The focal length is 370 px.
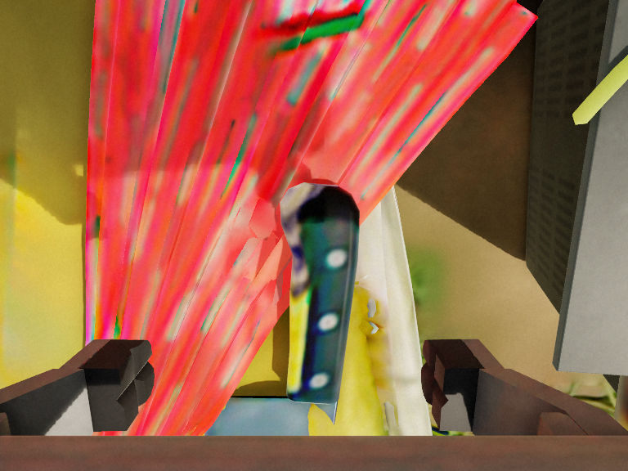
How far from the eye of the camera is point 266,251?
171mm

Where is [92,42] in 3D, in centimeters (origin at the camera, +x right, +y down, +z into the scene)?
(-8.3, -7.3, 13.8)

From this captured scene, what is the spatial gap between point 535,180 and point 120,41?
0.452m

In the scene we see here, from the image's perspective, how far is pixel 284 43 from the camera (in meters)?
0.142

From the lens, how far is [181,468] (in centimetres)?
4.9

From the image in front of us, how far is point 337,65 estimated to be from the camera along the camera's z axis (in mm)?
147

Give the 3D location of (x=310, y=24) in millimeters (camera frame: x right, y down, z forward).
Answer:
(-1, -81, 140)

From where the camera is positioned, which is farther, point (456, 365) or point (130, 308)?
point (130, 308)

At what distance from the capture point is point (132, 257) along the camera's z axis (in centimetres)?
15.3

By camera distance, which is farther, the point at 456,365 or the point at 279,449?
the point at 456,365

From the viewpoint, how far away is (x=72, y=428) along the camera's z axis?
0.287 feet

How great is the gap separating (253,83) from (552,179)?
1.192 feet

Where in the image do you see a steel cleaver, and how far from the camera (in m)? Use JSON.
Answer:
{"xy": [322, 298], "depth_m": 0.164}

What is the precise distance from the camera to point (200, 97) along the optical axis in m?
0.141

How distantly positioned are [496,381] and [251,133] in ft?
0.388

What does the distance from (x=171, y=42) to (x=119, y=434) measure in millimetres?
176

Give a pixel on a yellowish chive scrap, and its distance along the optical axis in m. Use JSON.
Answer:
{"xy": [614, 80], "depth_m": 0.170}

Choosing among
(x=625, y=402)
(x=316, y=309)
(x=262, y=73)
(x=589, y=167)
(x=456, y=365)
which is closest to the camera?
(x=456, y=365)

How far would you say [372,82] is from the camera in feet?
0.494
